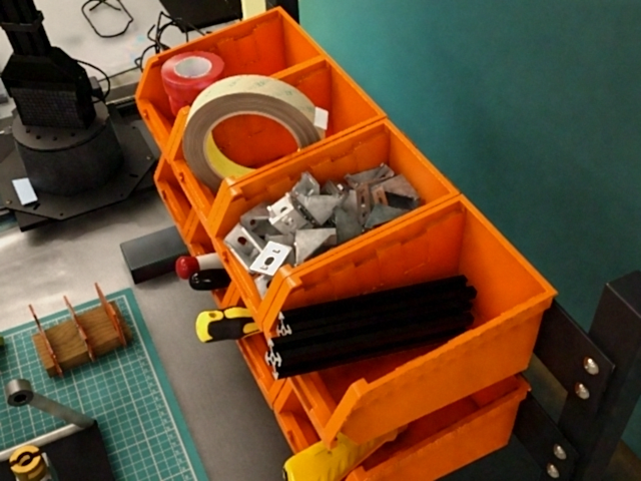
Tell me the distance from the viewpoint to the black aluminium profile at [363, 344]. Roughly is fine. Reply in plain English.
Around 50 centimeters.

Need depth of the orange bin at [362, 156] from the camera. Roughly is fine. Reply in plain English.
Roughly 60 centimeters from the viewpoint.

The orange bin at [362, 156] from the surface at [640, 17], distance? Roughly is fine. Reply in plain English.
My estimate is 23 centimeters.

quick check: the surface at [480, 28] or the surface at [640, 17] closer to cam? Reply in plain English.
The surface at [640, 17] is nearer.

